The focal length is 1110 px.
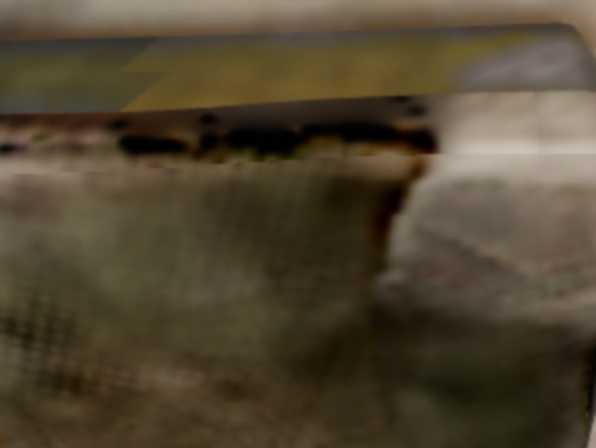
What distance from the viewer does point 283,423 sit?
11.6cm

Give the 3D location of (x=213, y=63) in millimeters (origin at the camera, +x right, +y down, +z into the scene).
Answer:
(-8, -15, 103)

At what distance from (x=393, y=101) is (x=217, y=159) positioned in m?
0.02

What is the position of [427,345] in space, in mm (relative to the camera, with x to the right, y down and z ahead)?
(12, 12, 107)

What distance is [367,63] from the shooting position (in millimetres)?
102

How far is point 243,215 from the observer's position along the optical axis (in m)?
0.10

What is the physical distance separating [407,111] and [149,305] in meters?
0.03

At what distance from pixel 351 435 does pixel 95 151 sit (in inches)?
1.74

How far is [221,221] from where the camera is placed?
0.315 ft

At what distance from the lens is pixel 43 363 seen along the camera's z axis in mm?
109

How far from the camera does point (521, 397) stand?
0.11 metres

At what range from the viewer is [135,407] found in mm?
113

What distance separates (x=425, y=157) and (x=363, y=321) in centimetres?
2.0

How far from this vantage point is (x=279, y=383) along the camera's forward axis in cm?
11.1

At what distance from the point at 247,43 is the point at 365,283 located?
25 millimetres

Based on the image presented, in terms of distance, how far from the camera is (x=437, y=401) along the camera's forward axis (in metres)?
0.11

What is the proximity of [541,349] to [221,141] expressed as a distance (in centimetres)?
3.9

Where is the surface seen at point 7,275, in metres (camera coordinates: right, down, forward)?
(-0.026, 0.005, 0.101)
